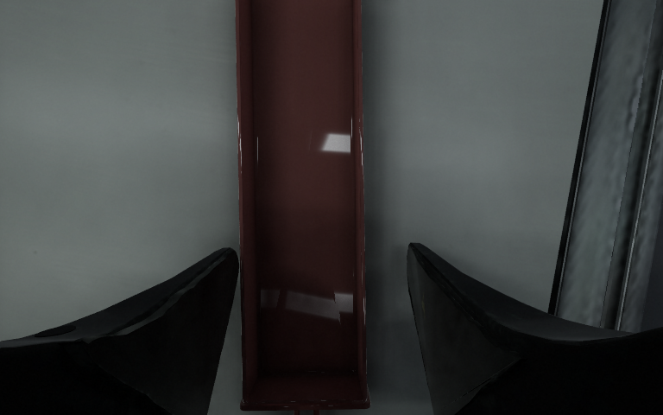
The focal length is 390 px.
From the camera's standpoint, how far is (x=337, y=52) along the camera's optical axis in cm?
16.2

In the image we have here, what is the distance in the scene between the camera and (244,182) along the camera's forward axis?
14.5cm

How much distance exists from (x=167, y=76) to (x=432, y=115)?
11.4 centimetres

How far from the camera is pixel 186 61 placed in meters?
0.165

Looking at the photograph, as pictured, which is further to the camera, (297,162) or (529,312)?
(297,162)

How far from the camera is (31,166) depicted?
0.165 meters

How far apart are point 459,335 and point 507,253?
3.45 inches

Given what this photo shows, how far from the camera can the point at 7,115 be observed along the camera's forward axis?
16.5cm

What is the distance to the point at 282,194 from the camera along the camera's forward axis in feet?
0.534

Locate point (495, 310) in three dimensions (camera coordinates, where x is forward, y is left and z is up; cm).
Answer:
(8.2, -3.5, -2.2)

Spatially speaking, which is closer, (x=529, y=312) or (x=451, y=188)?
(x=529, y=312)

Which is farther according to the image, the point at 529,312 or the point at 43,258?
the point at 43,258

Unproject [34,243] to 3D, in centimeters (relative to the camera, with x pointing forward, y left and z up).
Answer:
(16.6, 12.7, -1.5)

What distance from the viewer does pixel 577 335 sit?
0.061 metres

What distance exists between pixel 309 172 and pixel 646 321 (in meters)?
0.210

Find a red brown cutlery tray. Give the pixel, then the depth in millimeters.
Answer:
(301, 252), 163 millimeters

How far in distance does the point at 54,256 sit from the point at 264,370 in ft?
0.336

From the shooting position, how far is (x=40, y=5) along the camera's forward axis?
164mm
